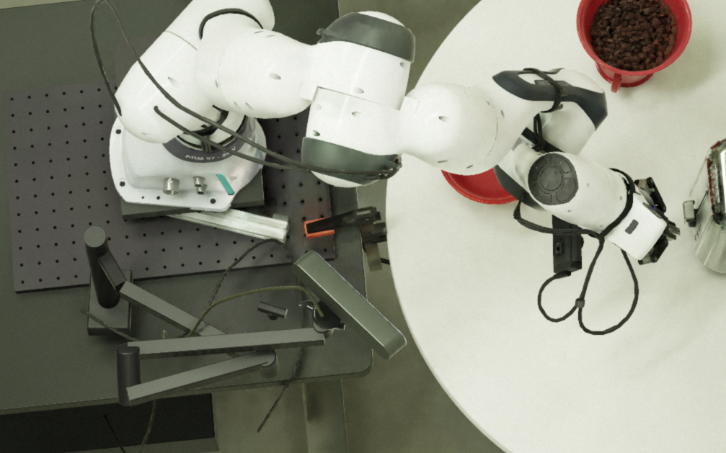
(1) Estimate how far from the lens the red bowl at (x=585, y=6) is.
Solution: roughly 13.9 feet
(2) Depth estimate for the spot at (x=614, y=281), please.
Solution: roughly 13.9 feet
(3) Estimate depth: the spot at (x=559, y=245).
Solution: roughly 13.2 feet
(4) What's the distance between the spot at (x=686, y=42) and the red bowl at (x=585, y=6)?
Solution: roughly 0.5 feet
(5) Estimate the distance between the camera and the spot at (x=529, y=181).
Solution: roughly 12.7 feet
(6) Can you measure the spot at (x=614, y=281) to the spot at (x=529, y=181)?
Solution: roughly 1.3 feet
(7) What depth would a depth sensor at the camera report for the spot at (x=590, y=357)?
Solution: roughly 13.7 feet
